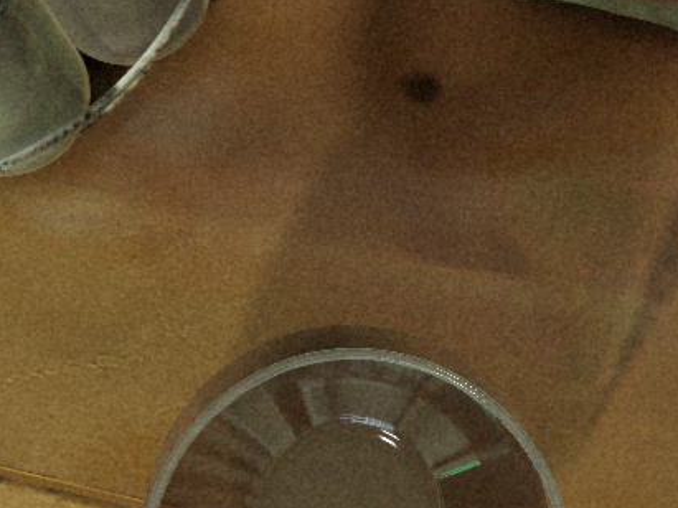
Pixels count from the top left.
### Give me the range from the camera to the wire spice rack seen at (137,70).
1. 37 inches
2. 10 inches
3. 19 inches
2. 10 inches

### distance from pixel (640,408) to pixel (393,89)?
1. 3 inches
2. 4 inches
2. 4 inches

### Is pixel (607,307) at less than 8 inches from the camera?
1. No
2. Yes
1. No

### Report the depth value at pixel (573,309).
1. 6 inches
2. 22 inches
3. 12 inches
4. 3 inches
3. 12 inches

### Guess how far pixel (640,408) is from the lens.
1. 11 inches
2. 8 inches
1. 11 inches

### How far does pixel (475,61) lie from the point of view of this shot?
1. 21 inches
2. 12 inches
2. 12 inches

